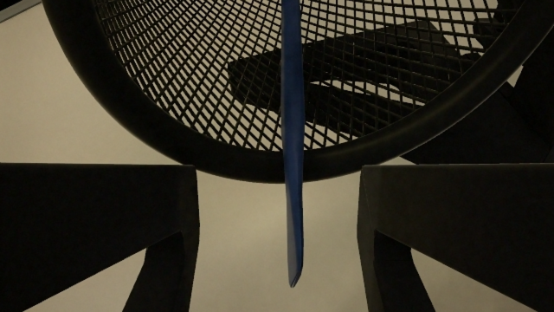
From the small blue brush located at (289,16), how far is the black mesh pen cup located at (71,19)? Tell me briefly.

It comes to 66 mm.

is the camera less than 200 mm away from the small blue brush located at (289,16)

Yes

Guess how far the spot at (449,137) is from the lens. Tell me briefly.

119 mm from the camera.

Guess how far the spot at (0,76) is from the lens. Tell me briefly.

287 mm.

